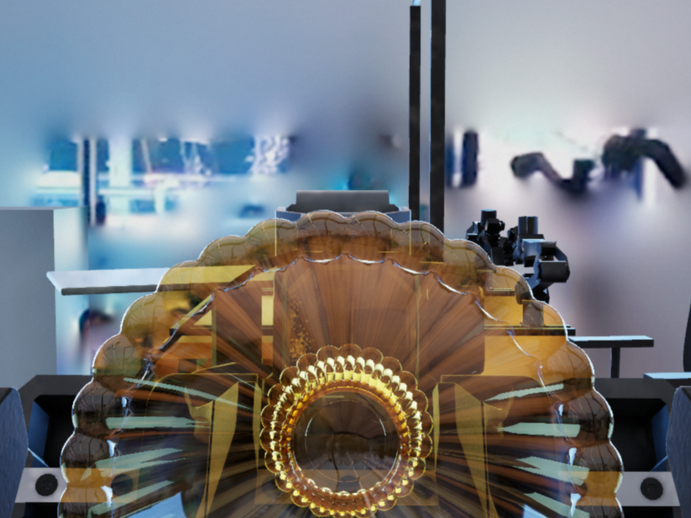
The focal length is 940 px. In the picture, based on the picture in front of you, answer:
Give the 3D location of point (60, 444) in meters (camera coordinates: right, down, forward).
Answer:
(-0.082, 0.054, 0.272)

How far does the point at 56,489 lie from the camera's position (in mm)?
249

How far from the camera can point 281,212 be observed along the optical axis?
0.562 metres

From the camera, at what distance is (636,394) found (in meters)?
0.260

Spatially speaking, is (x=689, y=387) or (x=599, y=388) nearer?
(x=689, y=387)

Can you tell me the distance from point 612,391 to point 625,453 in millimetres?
22

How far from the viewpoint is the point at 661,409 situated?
26.3 cm

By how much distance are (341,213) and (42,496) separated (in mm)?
295

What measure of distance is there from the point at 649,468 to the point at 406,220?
312 millimetres

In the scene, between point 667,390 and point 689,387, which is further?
point 667,390

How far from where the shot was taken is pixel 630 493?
0.247m

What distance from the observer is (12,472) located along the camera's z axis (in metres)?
0.112

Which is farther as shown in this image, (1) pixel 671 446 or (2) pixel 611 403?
(2) pixel 611 403

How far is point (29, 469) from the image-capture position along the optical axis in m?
0.252

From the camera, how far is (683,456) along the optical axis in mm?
110

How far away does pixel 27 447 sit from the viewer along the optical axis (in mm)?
117

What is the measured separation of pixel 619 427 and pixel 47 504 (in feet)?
0.531

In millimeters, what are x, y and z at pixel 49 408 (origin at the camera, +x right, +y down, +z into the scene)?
(-85, 43, 271)

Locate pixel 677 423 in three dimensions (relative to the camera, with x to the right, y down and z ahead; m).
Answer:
(0.040, 0.020, 0.112)
